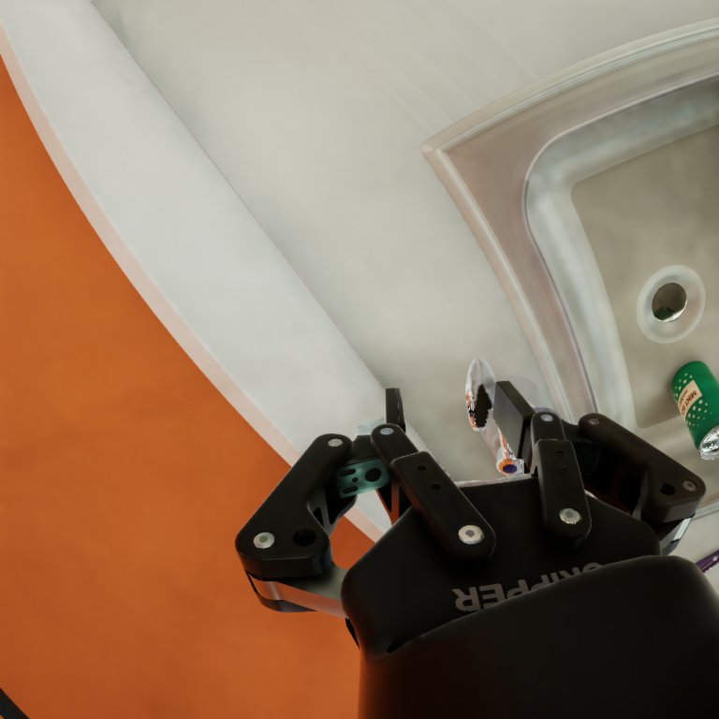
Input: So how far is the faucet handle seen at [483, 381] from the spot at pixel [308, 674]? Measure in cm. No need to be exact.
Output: 20 cm
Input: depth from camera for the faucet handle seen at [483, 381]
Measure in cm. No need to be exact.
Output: It's 15 cm away.
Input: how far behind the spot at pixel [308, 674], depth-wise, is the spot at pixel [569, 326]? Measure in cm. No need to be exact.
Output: 5 cm behind.
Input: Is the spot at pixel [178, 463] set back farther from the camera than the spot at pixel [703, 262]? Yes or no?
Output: No
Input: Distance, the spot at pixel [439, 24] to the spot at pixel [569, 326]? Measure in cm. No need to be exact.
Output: It's about 20 cm.
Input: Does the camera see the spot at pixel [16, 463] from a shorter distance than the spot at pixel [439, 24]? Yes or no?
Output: Yes
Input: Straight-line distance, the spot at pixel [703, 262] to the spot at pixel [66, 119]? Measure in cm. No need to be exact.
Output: I get 52 cm.
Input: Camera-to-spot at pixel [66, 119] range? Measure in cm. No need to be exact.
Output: That's 12 cm.
